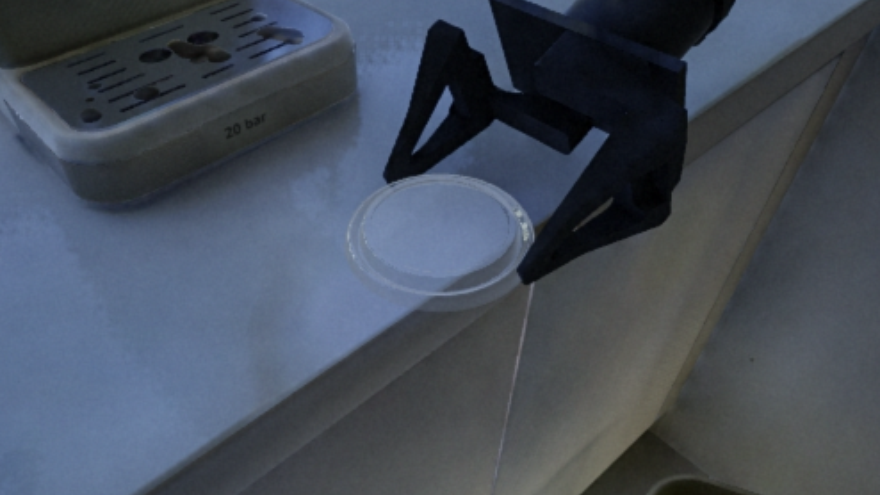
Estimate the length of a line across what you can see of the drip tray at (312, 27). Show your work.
True span ≈ 16.9 cm
Opposite edges: (49, 108), (315, 12)
Apparent span = √((315 - 49)² + (108 - 12)²) = 283 px
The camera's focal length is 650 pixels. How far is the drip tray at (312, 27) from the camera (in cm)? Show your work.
Distance from the camera = focal length · true span / apparent span = 650 · 16.9 / 283 = 38.8 cm
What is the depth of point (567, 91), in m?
0.284
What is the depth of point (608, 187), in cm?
26.0
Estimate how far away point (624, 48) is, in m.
0.271
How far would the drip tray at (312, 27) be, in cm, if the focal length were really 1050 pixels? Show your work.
Distance from the camera = focal length · true span / apparent span = 1050 · 16.9 / 283 = 62.7 cm
